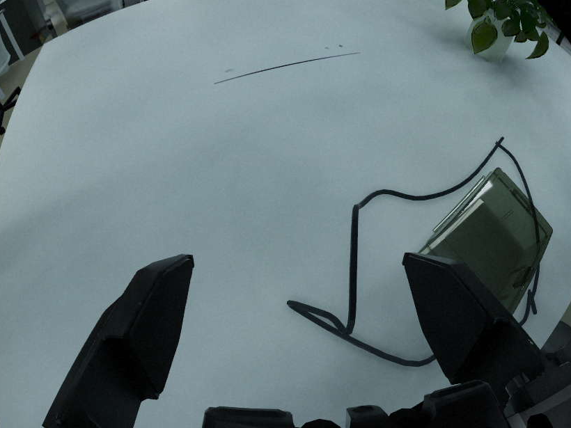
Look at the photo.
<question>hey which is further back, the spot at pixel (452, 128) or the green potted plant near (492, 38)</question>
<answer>I think the green potted plant near (492, 38).</answer>
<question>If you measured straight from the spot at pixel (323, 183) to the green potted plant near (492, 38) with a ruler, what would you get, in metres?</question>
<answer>Roughly 0.622 metres in a straight line.</answer>
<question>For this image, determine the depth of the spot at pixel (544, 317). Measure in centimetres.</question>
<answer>Maybe 24.1 centimetres.</answer>
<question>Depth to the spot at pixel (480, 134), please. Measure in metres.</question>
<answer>Around 0.387 metres.</answer>
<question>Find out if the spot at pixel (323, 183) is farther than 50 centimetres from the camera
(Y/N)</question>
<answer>N</answer>
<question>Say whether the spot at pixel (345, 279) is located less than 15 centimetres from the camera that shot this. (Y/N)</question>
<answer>N</answer>
